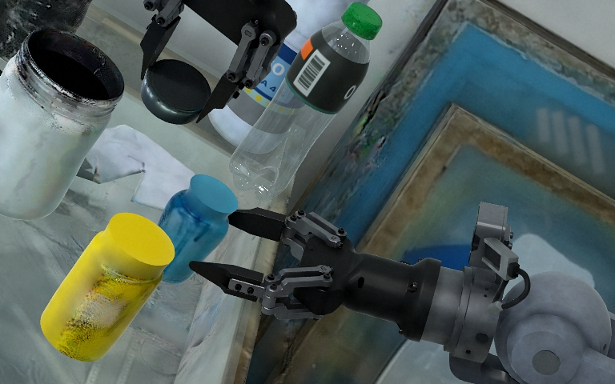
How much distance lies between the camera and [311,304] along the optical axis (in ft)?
4.25

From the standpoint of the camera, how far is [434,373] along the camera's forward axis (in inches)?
72.61

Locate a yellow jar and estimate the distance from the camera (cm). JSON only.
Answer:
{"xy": [147, 250], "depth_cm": 117.2}

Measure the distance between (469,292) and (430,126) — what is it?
0.50 metres

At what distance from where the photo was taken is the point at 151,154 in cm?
147.6

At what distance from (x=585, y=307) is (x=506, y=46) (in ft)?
1.67

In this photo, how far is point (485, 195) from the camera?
1759 millimetres

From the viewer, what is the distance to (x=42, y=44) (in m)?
1.28

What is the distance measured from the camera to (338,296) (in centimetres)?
129.6

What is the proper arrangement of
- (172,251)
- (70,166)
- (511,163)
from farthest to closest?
(511,163), (70,166), (172,251)

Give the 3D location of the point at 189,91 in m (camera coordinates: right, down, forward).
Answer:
(-0.084, -0.071, 1.151)

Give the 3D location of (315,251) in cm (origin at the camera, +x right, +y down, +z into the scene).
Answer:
(0.6, 4.9, 133.0)

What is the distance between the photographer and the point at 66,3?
4.674 feet

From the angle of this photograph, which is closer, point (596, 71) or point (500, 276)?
point (500, 276)

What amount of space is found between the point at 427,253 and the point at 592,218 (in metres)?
0.18

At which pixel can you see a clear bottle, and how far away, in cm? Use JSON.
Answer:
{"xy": [331, 62], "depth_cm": 142.5}

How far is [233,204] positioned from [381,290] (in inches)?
5.48

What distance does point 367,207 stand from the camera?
1816mm

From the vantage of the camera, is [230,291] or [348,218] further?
[348,218]
